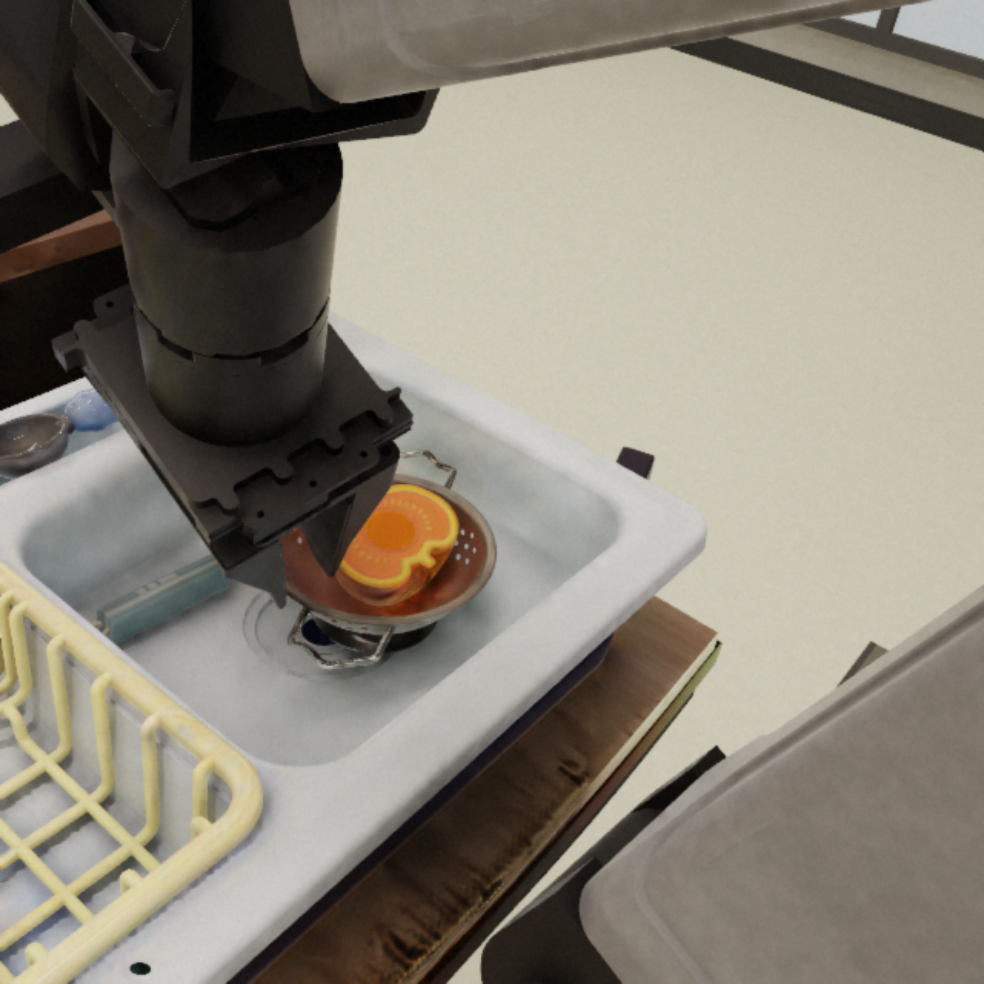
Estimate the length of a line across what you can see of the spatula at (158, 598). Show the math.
Actual span ≈ 1.7 cm
Edges: (150, 582), (168, 619)
Span in the image = √((168 - 150)² + (619 - 582)²) = 41 px
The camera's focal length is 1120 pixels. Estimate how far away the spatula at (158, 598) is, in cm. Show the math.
Distance = focal length · actual span / span in the image = 1120 · 1.7 / 41 = 46.4 cm
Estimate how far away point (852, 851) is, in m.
0.197
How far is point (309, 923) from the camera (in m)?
0.386
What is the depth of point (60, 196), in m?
0.361
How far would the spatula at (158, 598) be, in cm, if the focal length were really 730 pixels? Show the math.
Distance = focal length · actual span / span in the image = 730 · 1.7 / 41 = 30.3 cm
